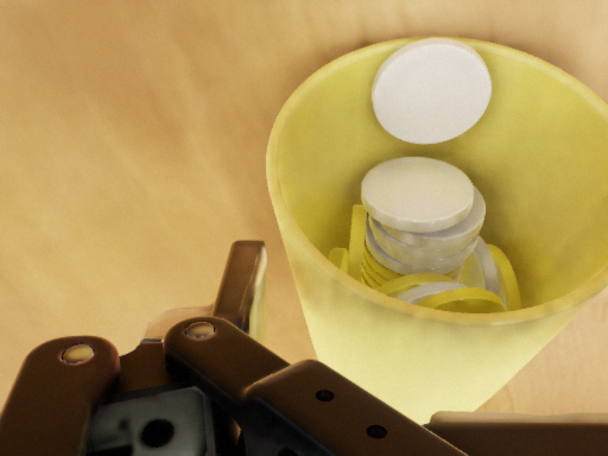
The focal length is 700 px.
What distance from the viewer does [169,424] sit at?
11.0cm

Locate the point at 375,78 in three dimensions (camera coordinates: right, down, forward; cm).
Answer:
(1.7, -3.6, 16.7)

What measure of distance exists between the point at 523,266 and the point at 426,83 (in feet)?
0.195

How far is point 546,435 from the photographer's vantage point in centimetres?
9.3

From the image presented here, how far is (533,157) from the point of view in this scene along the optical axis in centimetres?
17.5

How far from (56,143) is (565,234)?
0.134 meters

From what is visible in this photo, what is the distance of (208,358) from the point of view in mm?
105

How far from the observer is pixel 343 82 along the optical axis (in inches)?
6.51

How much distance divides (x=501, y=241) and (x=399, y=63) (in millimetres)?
64

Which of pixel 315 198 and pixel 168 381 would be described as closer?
pixel 168 381

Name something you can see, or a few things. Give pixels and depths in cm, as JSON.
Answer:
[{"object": "yellow disc", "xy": [358, 223], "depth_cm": 18.0}, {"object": "white disc", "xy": [439, 92], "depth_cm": 16.8}]

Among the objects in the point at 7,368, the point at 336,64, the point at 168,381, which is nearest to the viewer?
the point at 168,381

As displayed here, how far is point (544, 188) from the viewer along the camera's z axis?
17.5 cm

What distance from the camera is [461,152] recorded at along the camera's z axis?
0.188 m

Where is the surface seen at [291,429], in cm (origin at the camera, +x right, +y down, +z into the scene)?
(-0.2, 2.5, 8.7)

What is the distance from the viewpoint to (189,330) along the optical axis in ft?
0.368

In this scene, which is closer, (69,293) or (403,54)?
(403,54)

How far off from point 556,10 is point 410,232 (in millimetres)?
62
